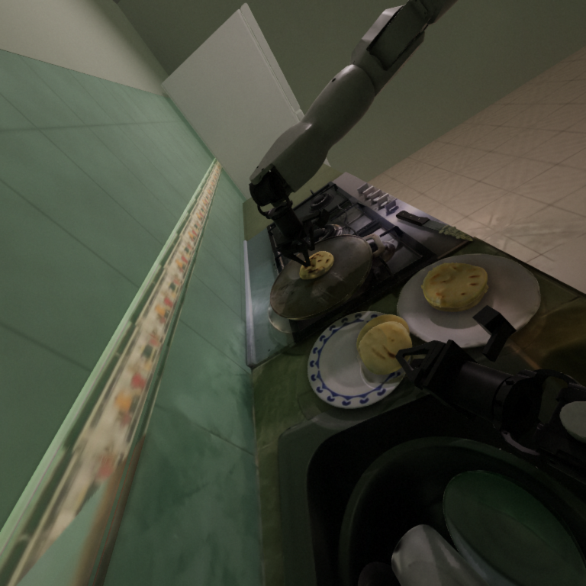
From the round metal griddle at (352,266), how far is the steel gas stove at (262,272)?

45.6cm

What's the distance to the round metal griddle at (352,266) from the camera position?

68.3cm

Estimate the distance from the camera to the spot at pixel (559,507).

32.8cm

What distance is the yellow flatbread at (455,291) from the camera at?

47.9cm

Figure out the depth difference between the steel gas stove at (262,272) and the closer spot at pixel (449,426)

57.2cm

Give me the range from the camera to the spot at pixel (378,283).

66.0cm

